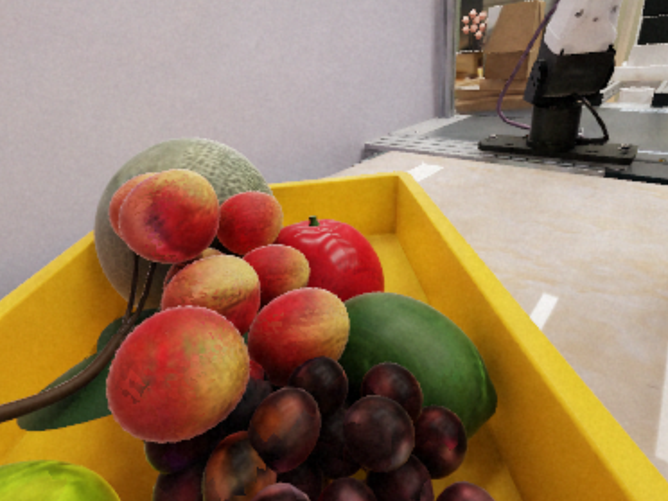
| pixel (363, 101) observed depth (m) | 0.67 |
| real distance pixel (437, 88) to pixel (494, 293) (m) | 0.83 |
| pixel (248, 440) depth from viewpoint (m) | 0.11 |
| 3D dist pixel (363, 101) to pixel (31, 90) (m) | 0.50 |
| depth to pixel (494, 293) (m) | 0.16 |
